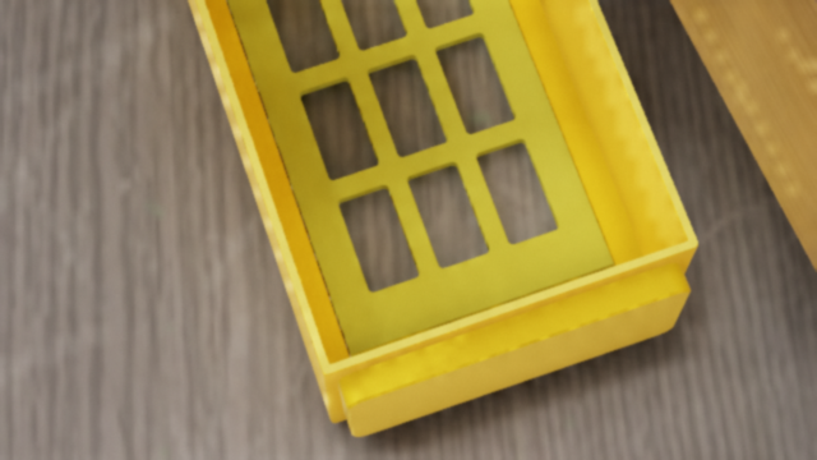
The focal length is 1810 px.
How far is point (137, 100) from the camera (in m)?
0.334
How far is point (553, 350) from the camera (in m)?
0.297
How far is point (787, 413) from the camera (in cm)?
31.3
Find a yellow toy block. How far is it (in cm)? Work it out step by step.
Pixel: (618, 196)
Endpoints: (263, 222), (636, 95)
Apparent span = √((636 - 263)² + (222 - 95)²) = 394 px
Physical span ≈ 6.5 cm
Depth = focal length · physical span / apparent span = 1810 · 6.5 / 394 = 29.9 cm
